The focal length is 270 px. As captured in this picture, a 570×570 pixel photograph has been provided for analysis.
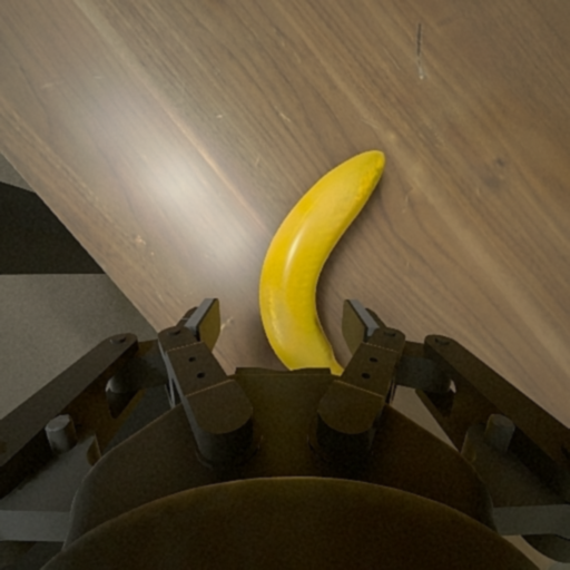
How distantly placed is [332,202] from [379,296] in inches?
3.19

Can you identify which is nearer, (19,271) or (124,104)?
(124,104)

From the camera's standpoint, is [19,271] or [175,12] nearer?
[175,12]

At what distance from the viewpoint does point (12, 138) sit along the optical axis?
19.1 centimetres

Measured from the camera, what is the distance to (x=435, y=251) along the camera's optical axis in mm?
197

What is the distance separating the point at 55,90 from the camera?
0.622 feet

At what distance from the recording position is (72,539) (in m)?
0.04

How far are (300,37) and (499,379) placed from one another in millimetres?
236

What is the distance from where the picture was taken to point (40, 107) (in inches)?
7.48

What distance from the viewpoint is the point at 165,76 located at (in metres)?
0.19

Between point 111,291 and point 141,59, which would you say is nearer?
point 141,59

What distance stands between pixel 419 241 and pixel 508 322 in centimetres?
9.1

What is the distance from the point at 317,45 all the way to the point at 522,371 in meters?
0.28

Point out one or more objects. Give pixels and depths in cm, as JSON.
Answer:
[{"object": "yellow banana", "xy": [296, 332], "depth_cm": 16.7}]

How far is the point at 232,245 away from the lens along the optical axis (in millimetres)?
196

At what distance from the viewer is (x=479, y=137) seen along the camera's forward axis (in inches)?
7.63

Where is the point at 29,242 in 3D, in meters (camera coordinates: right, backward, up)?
(-0.537, -0.565, 0.090)

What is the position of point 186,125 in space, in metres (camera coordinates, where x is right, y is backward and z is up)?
(-0.070, -0.191, 0.114)
